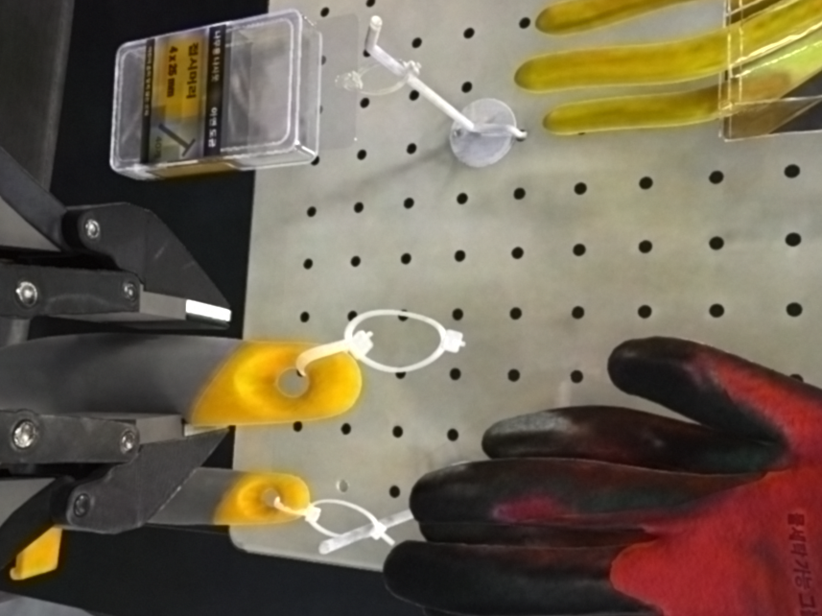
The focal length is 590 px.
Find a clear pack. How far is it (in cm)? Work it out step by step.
Location: (267, 98)
Endpoints: (254, 16), (271, 167)
Apparent span = √((271 − 254)² + (167 − 16)²) = 152 px
Real span ≈ 6.2 cm
Depth = focal length × real span ÷ apparent span = 590 × 6.2 ÷ 152 = 24.1 cm
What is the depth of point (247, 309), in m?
0.33
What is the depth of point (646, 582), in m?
0.16
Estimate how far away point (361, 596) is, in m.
0.34
